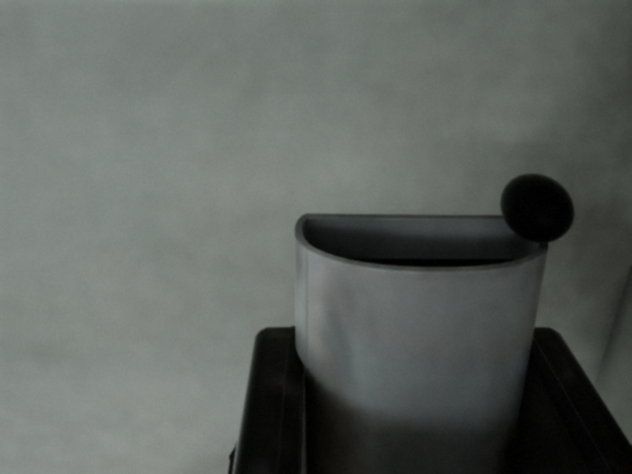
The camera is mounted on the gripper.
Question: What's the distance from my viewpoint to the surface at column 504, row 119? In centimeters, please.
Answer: about 15.6 cm

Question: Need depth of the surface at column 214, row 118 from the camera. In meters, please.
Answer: about 0.153 m

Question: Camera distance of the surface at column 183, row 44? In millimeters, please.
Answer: about 145 mm

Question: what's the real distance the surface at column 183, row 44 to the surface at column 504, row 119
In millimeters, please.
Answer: about 81 mm

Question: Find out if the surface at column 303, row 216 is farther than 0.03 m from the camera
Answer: yes

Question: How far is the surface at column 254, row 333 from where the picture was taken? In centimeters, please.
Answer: about 17.9 cm

